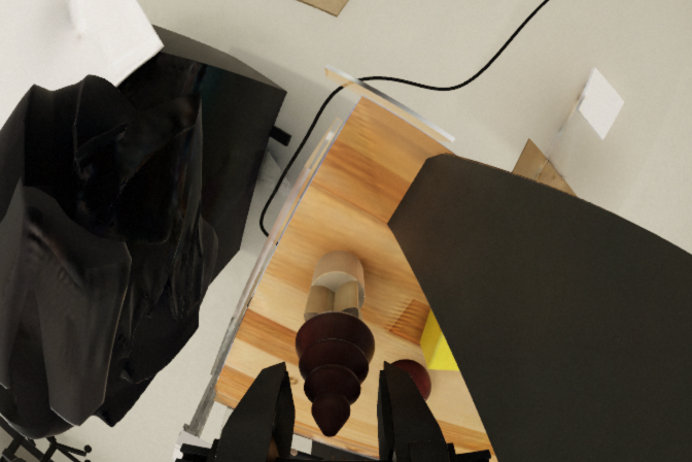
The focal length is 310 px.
will need to grip the dark red cone seen at <336, 351>, how wide is it

2.6 centimeters

Estimate the real-world distance between the bag seen at <66, 339> and the dark red cone seen at <336, 351>.

15.0 centimeters

